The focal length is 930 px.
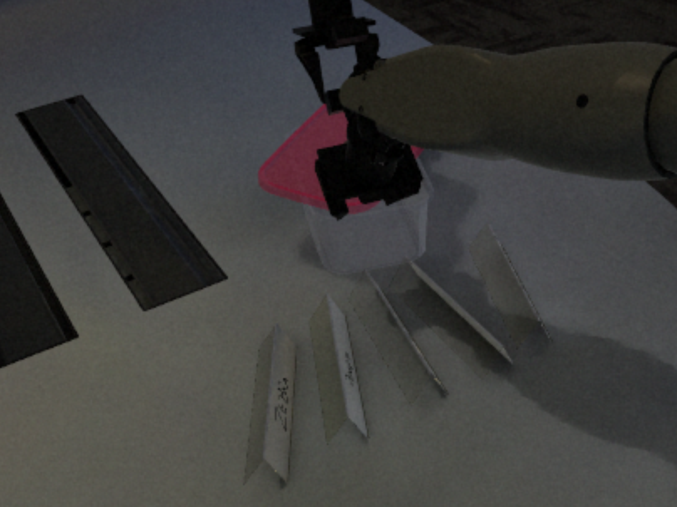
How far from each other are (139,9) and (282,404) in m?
1.180

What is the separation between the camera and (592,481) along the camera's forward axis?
0.912 metres

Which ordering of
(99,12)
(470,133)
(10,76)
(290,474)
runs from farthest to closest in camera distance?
(99,12), (10,76), (290,474), (470,133)

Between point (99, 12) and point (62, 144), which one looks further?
point (99, 12)

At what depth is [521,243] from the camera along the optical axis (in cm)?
122.7

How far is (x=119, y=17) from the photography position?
1.896 meters

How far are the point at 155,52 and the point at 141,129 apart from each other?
0.284 meters

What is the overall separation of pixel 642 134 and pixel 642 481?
41.1 centimetres

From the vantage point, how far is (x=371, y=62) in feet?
2.926

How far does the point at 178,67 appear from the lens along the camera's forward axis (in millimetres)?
1703

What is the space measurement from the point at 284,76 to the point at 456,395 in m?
0.821

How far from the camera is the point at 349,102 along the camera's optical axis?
0.883 metres

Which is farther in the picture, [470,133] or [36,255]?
[36,255]

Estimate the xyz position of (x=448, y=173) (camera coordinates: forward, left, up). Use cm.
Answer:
(137.3, -16.3, 11.9)

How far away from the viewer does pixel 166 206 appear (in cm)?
135.2

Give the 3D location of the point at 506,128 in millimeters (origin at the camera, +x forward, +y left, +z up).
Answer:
(748, -136, 102)

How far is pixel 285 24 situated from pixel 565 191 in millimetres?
753

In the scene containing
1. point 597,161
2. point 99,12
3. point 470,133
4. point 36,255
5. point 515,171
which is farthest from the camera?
point 99,12

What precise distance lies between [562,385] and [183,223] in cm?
58.4

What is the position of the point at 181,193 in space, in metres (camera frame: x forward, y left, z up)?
(1.378, 0.228, 0.088)

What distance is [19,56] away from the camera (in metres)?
1.782

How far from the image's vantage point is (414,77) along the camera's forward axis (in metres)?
0.821

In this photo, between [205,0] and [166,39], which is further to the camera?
[205,0]
